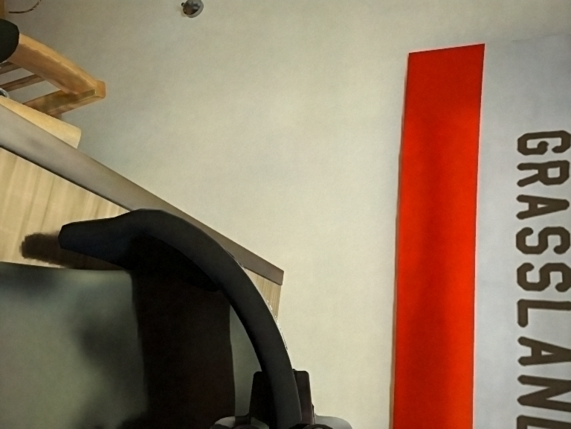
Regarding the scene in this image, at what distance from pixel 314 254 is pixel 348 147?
21.5 centimetres

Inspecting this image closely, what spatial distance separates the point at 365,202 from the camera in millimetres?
864

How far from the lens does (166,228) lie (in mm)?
149

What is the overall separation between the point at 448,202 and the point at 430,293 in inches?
6.17

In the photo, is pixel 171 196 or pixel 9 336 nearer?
pixel 9 336

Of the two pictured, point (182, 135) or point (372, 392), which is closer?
point (372, 392)

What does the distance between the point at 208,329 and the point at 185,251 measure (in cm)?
9.7

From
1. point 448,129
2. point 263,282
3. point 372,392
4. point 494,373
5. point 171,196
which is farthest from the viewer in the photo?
point 171,196

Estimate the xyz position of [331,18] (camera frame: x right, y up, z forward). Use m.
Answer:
(0.099, 0.417, 1.010)

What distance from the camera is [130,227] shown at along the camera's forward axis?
0.15 meters

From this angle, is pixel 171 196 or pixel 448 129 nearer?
pixel 448 129

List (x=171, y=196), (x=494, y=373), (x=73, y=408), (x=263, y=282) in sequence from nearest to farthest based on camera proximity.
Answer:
(x=73, y=408)
(x=263, y=282)
(x=494, y=373)
(x=171, y=196)

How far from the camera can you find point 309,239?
0.88 meters

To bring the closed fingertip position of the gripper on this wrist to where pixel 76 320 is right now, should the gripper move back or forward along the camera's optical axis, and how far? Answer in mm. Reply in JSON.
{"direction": "back", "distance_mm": 30}

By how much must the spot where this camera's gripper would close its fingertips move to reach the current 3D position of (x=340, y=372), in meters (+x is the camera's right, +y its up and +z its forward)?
(0.093, -0.196, 0.613)

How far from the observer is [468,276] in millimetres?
755

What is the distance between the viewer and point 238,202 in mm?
960

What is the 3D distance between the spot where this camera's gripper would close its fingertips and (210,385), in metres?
0.06

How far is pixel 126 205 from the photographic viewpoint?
0.721 feet

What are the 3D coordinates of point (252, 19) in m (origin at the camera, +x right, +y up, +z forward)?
(-0.076, 0.448, 1.089)

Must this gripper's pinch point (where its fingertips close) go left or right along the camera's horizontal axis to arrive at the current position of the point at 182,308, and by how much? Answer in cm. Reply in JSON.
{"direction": "left", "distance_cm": 4.5}

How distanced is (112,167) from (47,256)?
3.249ft

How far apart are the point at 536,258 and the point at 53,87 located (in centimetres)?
121.8

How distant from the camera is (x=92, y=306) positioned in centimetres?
15.7

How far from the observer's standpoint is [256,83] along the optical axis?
1032 mm

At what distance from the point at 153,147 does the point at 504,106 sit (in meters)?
0.73

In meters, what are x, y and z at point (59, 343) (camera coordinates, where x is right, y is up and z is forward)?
(-0.069, -0.039, 0.144)
